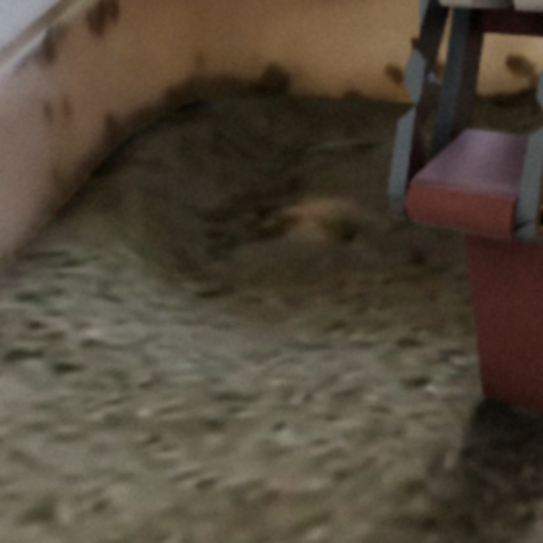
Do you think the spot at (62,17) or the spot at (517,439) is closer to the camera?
The spot at (517,439).
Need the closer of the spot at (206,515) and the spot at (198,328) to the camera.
The spot at (206,515).
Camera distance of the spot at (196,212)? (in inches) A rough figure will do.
13 inches.
